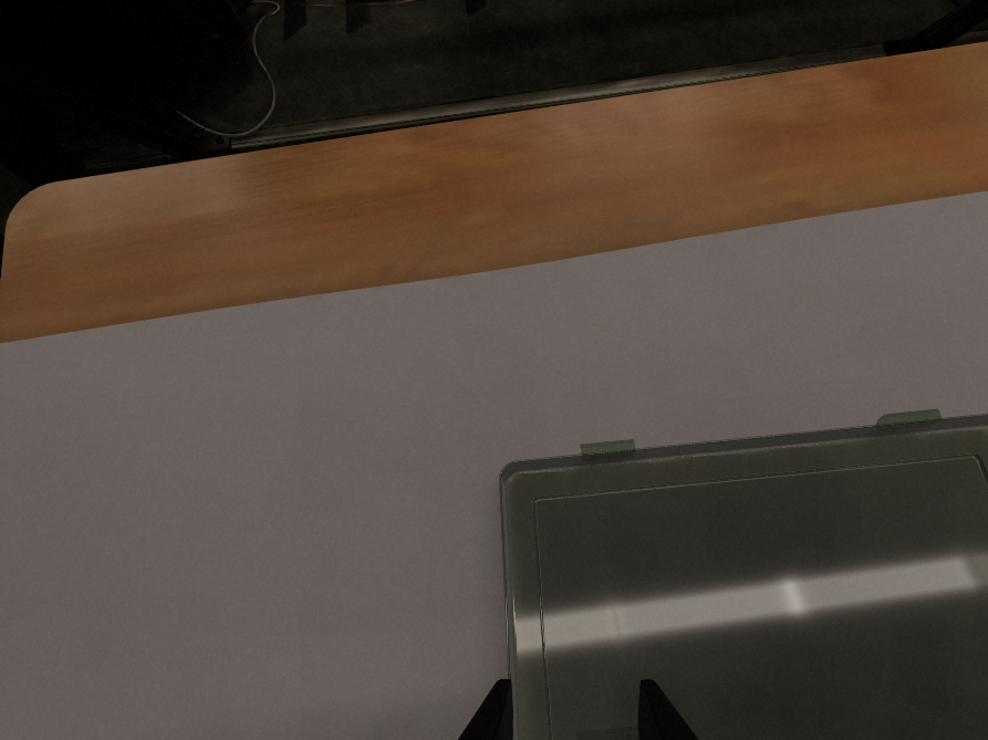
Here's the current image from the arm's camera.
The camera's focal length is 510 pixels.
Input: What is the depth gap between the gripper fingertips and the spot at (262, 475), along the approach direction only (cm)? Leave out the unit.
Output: 9.8
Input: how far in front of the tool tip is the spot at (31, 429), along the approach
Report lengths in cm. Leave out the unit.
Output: 11.0
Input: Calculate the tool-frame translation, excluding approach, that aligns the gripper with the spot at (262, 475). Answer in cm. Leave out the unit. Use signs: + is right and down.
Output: [-12.5, -1.3]
